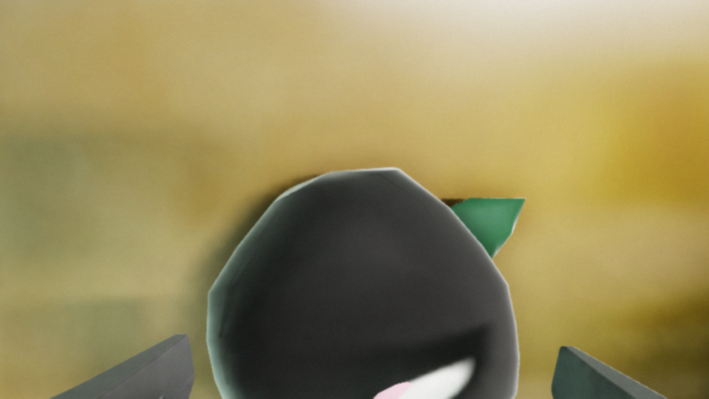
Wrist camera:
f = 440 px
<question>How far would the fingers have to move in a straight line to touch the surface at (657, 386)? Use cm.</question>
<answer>14 cm</answer>
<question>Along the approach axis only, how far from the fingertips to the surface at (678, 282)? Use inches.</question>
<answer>2 in</answer>
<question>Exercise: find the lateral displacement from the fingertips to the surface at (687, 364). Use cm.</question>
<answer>13 cm right</answer>
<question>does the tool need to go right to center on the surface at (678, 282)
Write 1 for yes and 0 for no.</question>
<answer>1</answer>
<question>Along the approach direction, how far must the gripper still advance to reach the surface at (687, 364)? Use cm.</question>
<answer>6 cm</answer>
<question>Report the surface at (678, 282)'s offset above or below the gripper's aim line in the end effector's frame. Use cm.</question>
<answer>1 cm down</answer>
